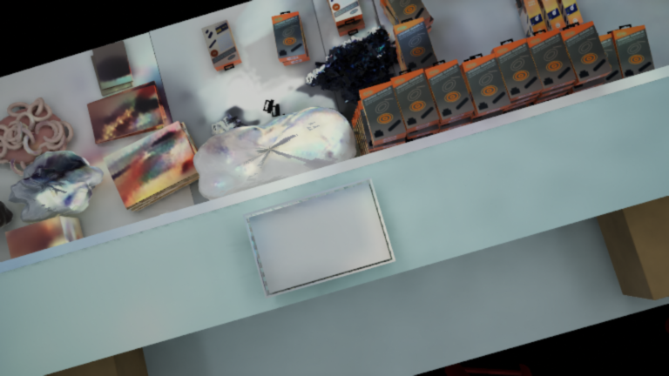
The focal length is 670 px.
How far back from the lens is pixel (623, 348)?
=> roughly 299 cm
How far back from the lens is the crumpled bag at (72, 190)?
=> roughly 232 cm
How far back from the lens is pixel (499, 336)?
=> roughly 232 cm
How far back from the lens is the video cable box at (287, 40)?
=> roughly 237 cm
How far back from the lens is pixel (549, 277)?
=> roughly 232 cm
